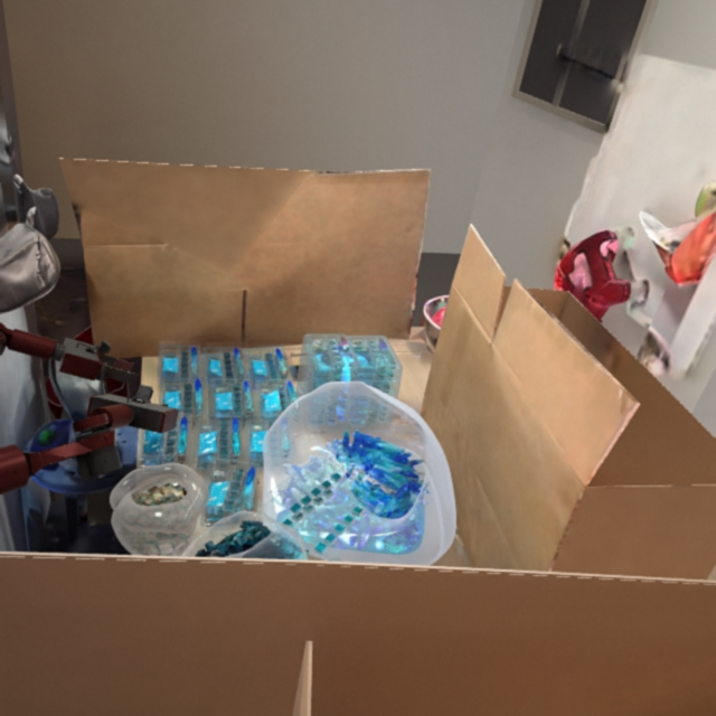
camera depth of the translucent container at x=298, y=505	120 cm
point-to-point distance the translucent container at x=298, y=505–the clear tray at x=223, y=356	62 cm
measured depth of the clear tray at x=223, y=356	168 cm
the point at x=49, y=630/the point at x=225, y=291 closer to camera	the point at x=49, y=630
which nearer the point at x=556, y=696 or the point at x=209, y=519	the point at x=556, y=696
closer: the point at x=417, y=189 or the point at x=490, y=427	the point at x=490, y=427
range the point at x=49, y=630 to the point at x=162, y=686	11 cm
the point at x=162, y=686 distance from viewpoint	48 cm
